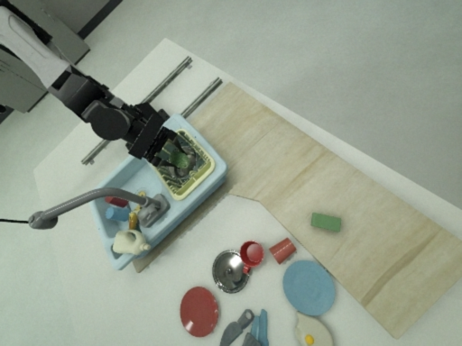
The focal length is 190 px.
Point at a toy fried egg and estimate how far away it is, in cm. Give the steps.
Pixel: (307, 329)
Opposite edges: (295, 328), (327, 328)
Size in the image = 327 - 295 = 32 px
Actual size ≈ 6.2 cm
Distance = focal length * actual size / size in the image = 190 * 6.2 / 32 = 36.8 cm
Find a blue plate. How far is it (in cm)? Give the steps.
Pixel: (315, 299)
Opposite edges: (283, 287), (334, 287)
Size in the image = 334 - 283 = 51 px
Actual size ≈ 10.5 cm
Distance = focal length * actual size / size in the image = 190 * 10.5 / 51 = 39.1 cm
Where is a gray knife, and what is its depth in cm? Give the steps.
Pixel: (226, 339)
Opposite edges: (220, 343), (252, 312)
Size in the image = sqrt((252 - 220)^2 + (343 - 312)^2) = 45 px
Actual size ≈ 10.3 cm
Distance = focal length * actual size / size in the image = 190 * 10.3 / 45 = 43.5 cm
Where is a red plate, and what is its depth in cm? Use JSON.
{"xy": [201, 309], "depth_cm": 48.1}
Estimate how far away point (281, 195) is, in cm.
49.9
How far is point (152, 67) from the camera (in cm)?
88.4
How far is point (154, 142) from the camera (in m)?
0.439
